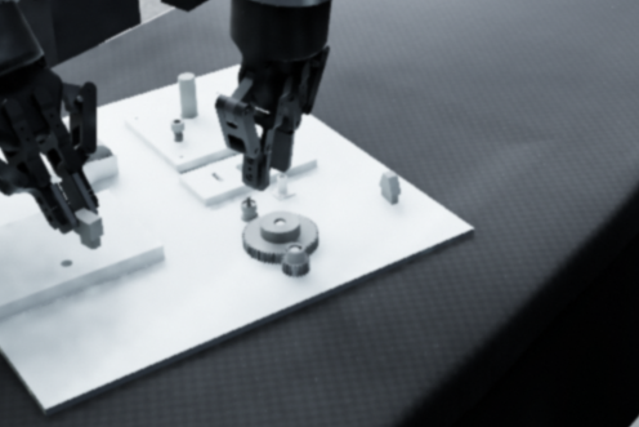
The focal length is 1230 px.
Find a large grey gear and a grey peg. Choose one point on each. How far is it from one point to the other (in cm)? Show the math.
Large grey gear: pixel (262, 235), depth ~ 100.4 cm
Grey peg: pixel (186, 106), depth ~ 118.0 cm
Gap in the image plane ~ 14.0 cm
Depth gap = 118.0 - 100.4 = 17.6 cm
Straight-line distance = sqrt(gap in the image plane**2 + depth gap**2) = sqrt(14.0**2 + 17.6**2) = 22.5 cm
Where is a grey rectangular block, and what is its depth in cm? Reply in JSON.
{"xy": [94, 227], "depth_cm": 92.7}
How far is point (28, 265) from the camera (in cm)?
97.2
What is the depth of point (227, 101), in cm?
90.9
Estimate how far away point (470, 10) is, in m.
1.429
